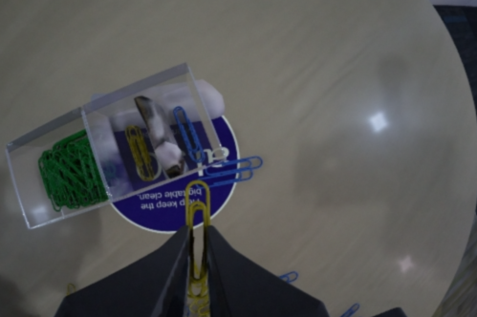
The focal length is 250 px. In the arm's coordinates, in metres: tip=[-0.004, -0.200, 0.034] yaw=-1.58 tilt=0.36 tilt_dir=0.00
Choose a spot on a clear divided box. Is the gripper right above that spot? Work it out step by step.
Clear divided box: pixel (124, 108)
Where the gripper would land: (201, 201)
Gap right in the picture ≈ -0.067 m
Gap up in the picture ≈ 0.080 m
Picture right, in the arm's axes = (cos(yaw), sin(yaw)) = (cos(-1.58), sin(-1.58)) = (-0.009, -1.000)
Picture up, in the arm's axes = (-sin(yaw), cos(yaw)) = (1.000, -0.009)
Move = gap right · picture right + gap up · picture up = -0.067 · (-0.009, -1.000) + 0.080 · (1.000, -0.009) = (0.081, 0.066) m
Goal = tip + move = (-0.004, -0.200) + (0.081, 0.066) = (0.077, -0.134) m
Distance to move = √(0.081² + 0.066²) = 0.104 m
Lined up (within 0.02 m)? 0.104 ≥ 0.02, so no
